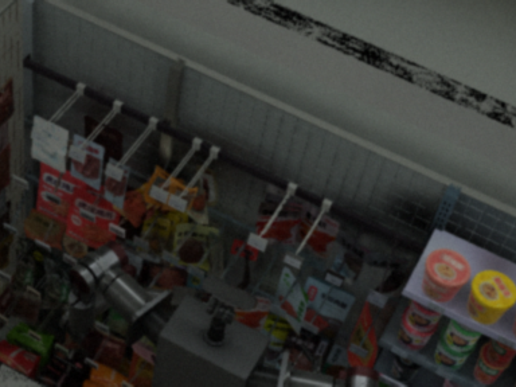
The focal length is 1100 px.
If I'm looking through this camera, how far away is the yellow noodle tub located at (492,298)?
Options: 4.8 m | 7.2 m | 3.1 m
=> 3.1 m
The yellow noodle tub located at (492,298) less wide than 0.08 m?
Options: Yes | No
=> No
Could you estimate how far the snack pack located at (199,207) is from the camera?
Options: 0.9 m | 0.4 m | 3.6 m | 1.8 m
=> 3.6 m
